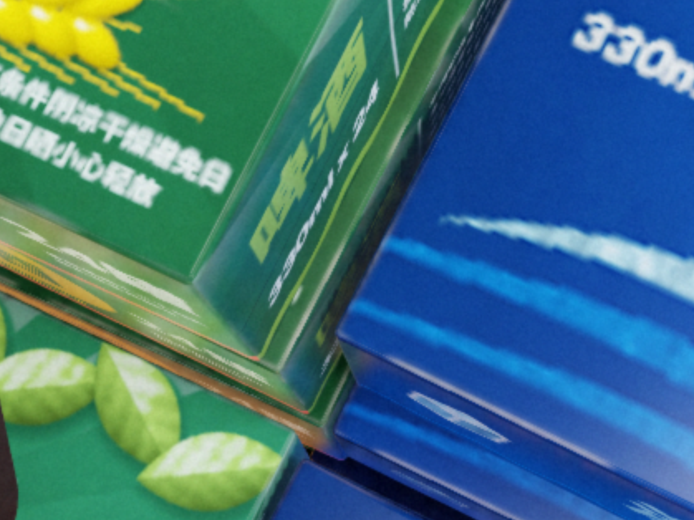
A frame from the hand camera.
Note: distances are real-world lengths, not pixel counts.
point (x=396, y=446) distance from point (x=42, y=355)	6 inches
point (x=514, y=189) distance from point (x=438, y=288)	2 inches
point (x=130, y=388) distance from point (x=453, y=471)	6 inches
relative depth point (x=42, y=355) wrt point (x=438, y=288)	4 inches
